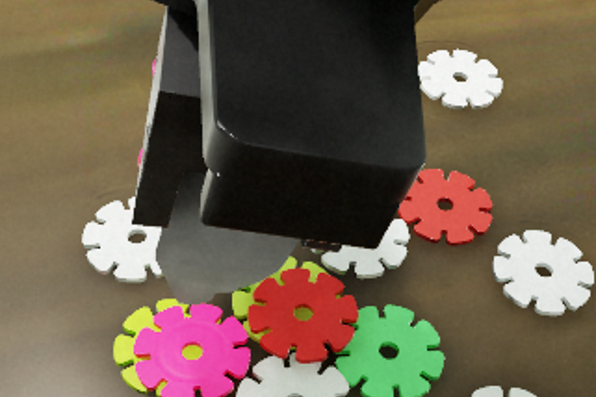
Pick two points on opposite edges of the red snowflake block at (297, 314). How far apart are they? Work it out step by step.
Real size: about 3.0 cm
Edges: (252, 304), (352, 327)
Size in the image = sqrt((352 - 252)^2 + (327 - 304)^2) = 103 px
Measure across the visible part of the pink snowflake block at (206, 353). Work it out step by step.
Real size: about 2.7 cm
Edges: (150, 358), (248, 350)
Size in the image = sqrt((248 - 150)^2 + (358 - 350)^2) = 98 px
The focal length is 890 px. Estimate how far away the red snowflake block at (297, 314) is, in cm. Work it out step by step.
Depth = focal length * real size / size in the image = 890 * 3.0 / 103 = 25.9 cm
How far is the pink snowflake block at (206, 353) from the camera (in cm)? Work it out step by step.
Depth = focal length * real size / size in the image = 890 * 2.7 / 98 = 24.5 cm
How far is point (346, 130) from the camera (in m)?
0.107
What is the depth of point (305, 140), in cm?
10.4
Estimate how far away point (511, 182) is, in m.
0.309
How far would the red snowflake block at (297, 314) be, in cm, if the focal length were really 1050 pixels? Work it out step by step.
Depth = focal length * real size / size in the image = 1050 * 3.0 / 103 = 30.6 cm
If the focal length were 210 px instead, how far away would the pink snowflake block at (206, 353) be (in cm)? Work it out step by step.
Depth = focal length * real size / size in the image = 210 * 2.7 / 98 = 5.8 cm
